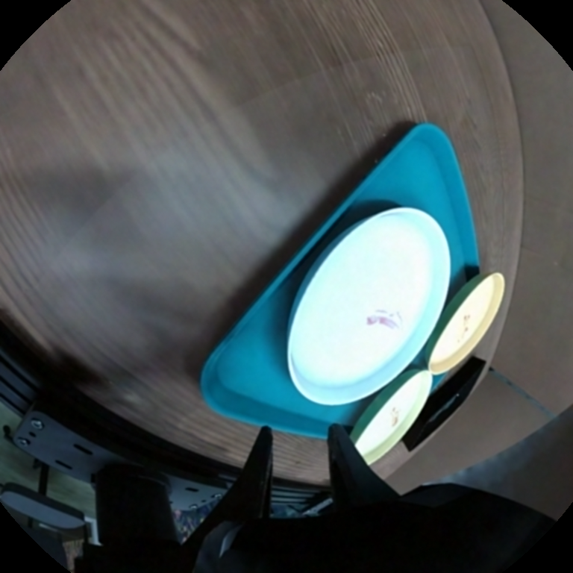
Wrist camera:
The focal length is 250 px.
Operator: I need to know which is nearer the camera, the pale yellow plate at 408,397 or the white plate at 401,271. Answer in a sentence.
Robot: The white plate is closest.
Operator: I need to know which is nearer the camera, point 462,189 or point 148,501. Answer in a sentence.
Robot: Point 148,501 is closest.
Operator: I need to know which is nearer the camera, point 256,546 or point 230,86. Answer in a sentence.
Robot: Point 256,546 is closest.
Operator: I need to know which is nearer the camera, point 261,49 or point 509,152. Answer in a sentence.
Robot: Point 261,49 is closest.
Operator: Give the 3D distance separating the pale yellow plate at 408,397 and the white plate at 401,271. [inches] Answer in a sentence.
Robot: I'd say 10.1 in.
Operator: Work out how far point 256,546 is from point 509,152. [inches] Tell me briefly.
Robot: 20.9 in or so.
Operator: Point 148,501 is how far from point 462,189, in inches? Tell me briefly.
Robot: Looks like 14.9 in.
